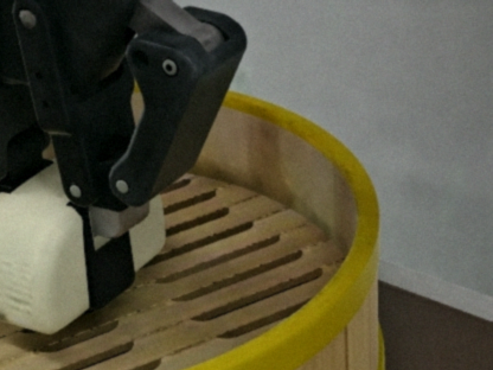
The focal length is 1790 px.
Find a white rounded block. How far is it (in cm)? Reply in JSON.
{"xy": [46, 253], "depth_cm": 53.8}
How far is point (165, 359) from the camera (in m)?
0.56
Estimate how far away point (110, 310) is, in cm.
58.5
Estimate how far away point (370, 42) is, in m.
1.41
